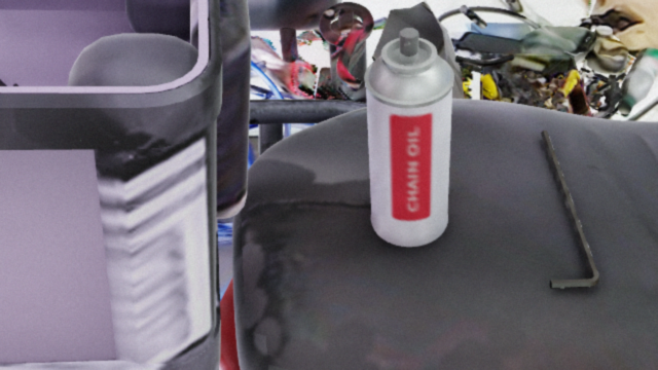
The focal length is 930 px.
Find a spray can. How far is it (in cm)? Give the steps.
Pixel: (408, 220)
Edges: (368, 137), (450, 137)
Size in the image = 450 - 368 = 82 px
Actual size ~ 5.0 cm
Distance = focal length * actual size / size in the image = 930 * 5.0 / 82 = 56.7 cm
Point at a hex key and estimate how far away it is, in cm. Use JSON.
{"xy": [589, 260], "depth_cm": 59.8}
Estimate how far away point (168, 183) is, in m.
0.383
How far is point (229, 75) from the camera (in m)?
0.455
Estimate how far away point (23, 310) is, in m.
0.428
